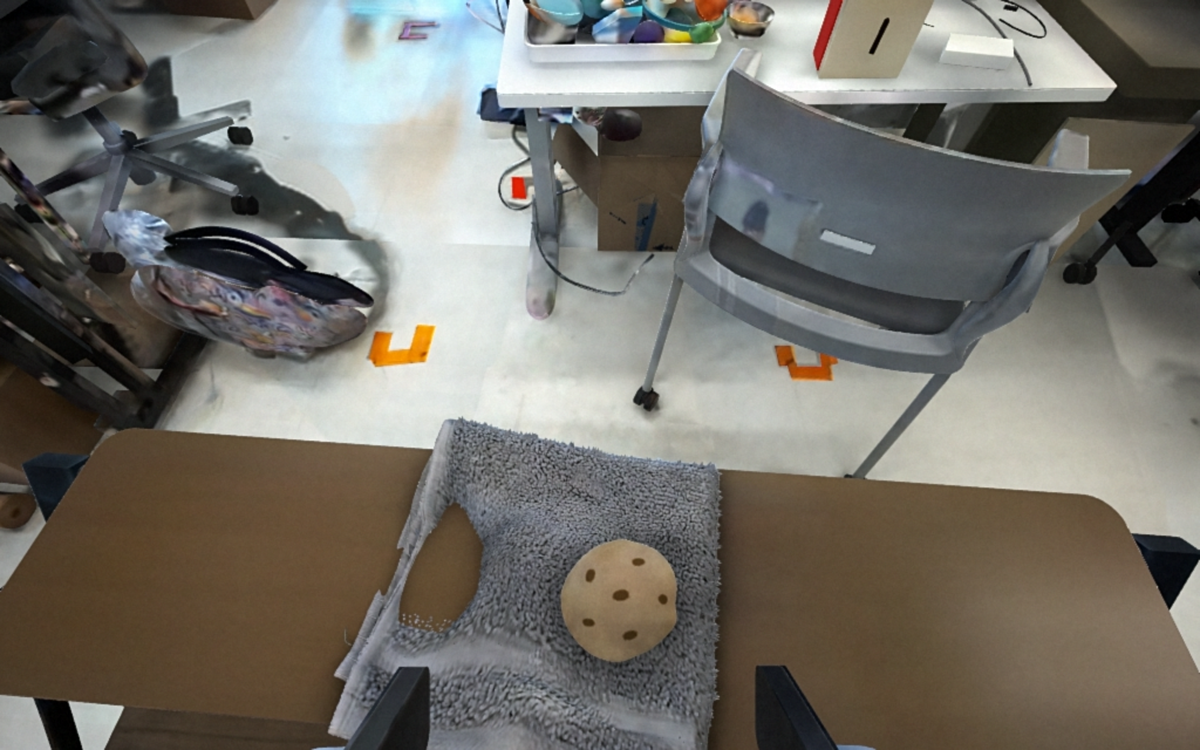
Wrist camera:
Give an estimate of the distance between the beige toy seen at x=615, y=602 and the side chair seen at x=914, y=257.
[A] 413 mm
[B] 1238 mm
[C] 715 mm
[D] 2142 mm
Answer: C
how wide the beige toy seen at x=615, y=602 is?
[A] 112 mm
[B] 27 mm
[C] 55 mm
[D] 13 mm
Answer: C
